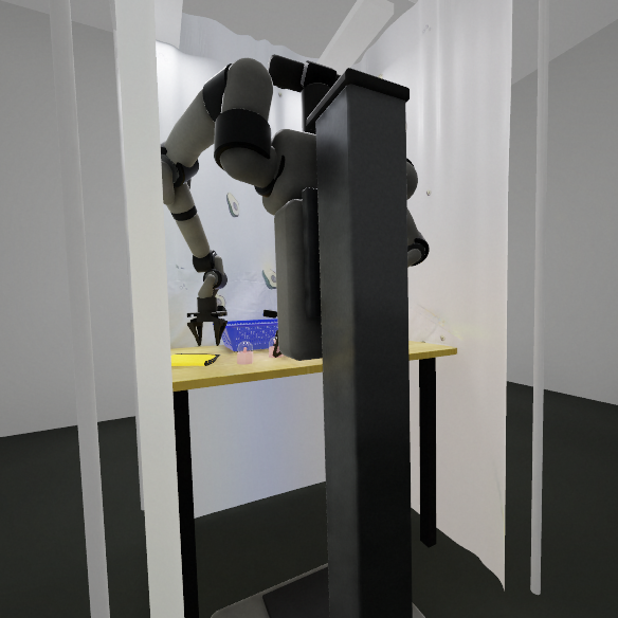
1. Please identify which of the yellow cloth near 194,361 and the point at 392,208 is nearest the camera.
the point at 392,208
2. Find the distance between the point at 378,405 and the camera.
17.8 inches
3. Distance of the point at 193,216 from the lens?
31.6 inches
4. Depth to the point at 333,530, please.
19.9 inches
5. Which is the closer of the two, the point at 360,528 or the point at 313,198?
the point at 360,528
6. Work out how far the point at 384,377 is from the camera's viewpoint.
18.0 inches
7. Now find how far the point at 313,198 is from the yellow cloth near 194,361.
23.0 inches
